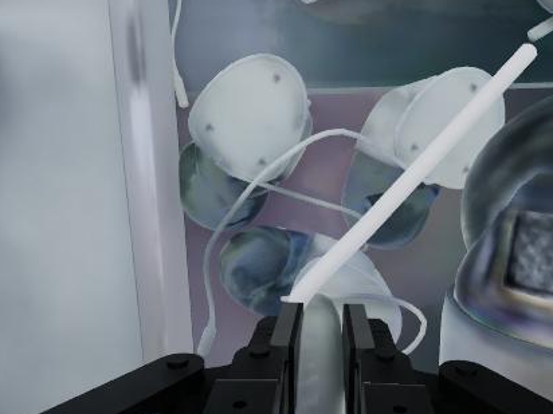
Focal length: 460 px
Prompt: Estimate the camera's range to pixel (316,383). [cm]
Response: 12.6 cm

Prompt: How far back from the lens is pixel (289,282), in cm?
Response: 36.6 cm

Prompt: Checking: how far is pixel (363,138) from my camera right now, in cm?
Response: 29.9 cm

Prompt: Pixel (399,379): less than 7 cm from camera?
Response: Nope

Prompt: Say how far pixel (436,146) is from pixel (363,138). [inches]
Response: 5.4 in

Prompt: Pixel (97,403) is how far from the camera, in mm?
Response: 92 mm

